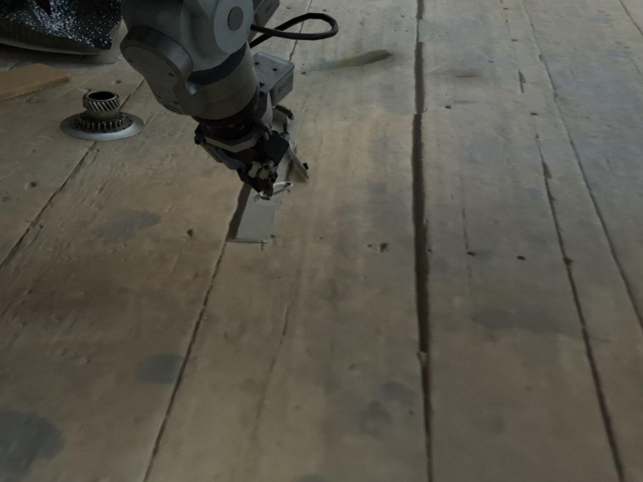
Estimate the real-world distance between point (204, 49) and the silver metal clutch hub located at (101, 106). Tell me briefly.
=> Straight line: 58 centimeters.
Estimate the real-world distance between point (241, 127) and point (113, 104). Tell me briefly.
=> Straight line: 47 centimeters.
Estimate the real-world distance between point (270, 217) and point (292, 87). Tell me briefly.
=> Straight line: 19 centimeters.
Estimate the real-world distance between point (140, 43) and point (248, 234). Tell me briefly.
=> Straight line: 37 centimeters.
How far away from the viewer does point (140, 43) sit? Tell me briefly.
=> Roughly 80 centimeters from the viewpoint.
Is the silver metal clutch hub located at (101, 106) nearer the camera than point (292, 87), or is it the reverse? Tell me briefly.
=> point (292, 87)
As seen in the photo, which lies farther from the camera: point (113, 104) or point (248, 234)? Tell me briefly.
=> Farther: point (113, 104)
